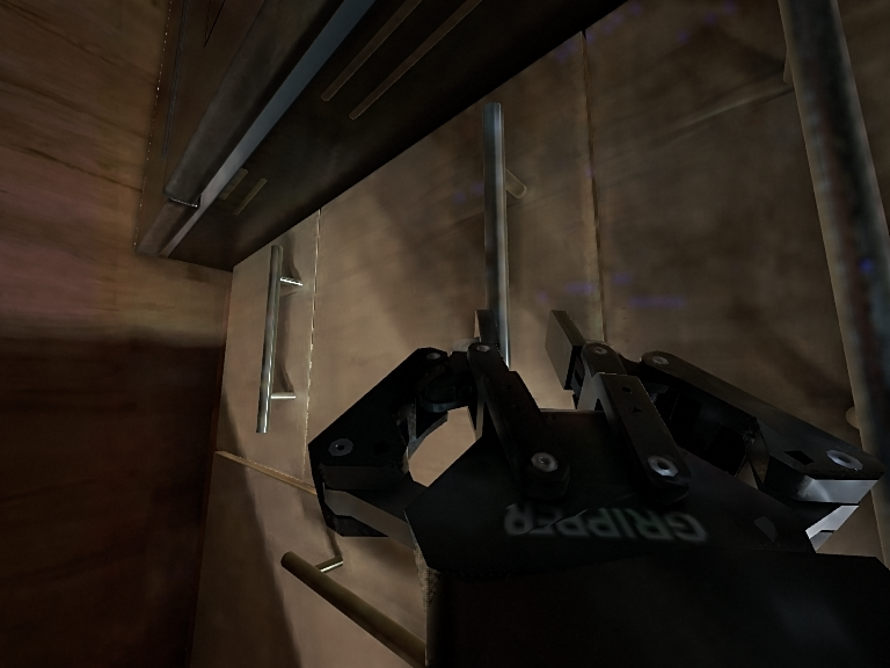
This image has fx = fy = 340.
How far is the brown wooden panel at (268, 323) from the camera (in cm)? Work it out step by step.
Actual size ≈ 27.7 cm
Endpoints: (259, 464), (274, 238)
Size in pixels = sqrt((274 - 259)^2 + (464 - 238)^2) = 226 px
Depth = focal length * actual size / size in pixels = 340 * 27.7 / 226 = 41.7 cm
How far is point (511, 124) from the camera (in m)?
0.221
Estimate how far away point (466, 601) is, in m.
0.047
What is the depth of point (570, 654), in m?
0.036
